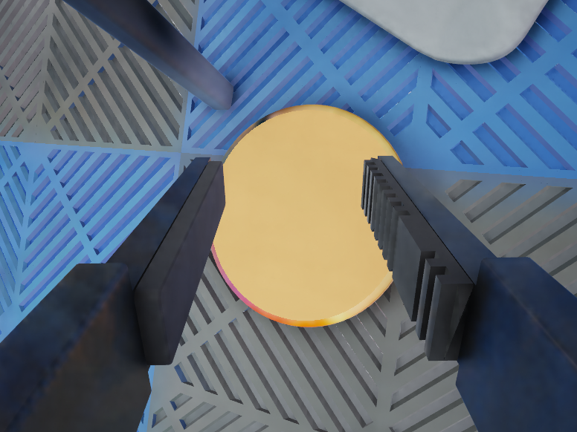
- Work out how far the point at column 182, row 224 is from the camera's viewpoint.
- 7 cm
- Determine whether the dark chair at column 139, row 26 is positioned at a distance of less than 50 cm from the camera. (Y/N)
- Y
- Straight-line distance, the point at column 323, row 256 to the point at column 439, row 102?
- 13 cm
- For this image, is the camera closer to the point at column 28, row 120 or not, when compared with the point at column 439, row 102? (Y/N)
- N
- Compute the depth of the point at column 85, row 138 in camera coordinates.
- 41 cm
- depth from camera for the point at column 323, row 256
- 27 cm
